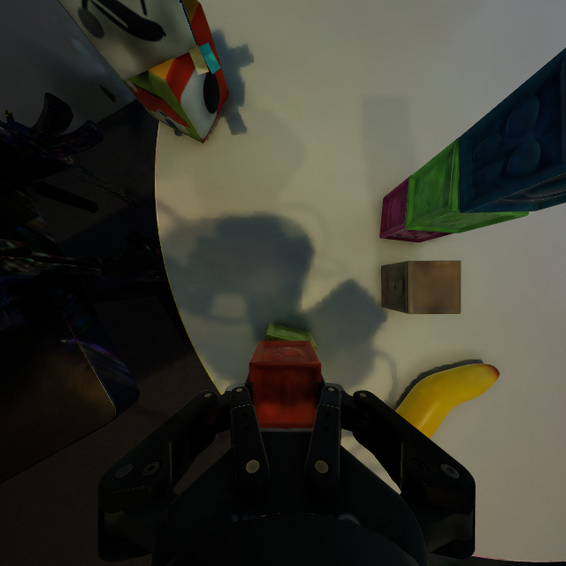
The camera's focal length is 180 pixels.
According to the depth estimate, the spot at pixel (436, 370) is 24.1 cm from the camera.
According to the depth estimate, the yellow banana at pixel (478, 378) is 20.9 cm from the camera.
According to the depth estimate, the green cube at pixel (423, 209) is 16.4 cm from the camera.
